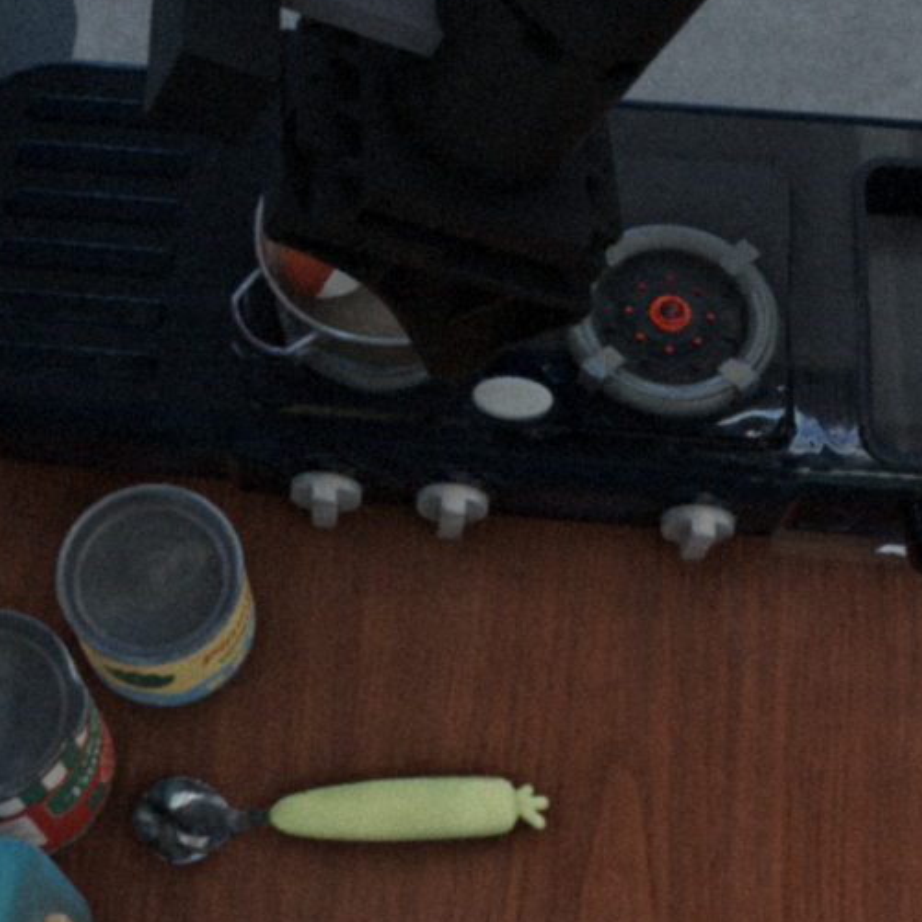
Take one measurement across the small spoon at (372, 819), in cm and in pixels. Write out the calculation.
Physical size ≈ 14.6 cm
Edge pixels: (132, 819), (544, 819)
Size in the image = 544 − 132 = 412 px
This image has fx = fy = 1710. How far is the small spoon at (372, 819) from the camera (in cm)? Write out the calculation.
Distance from the camera = focal length × physical size / size in the image = 1710 × 14.6 / 412 = 60.6 cm
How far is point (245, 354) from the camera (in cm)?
65.2
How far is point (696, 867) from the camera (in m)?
0.606
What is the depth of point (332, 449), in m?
0.637
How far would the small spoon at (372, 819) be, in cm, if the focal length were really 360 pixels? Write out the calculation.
Distance from the camera = focal length × physical size / size in the image = 360 × 14.6 / 412 = 12.8 cm
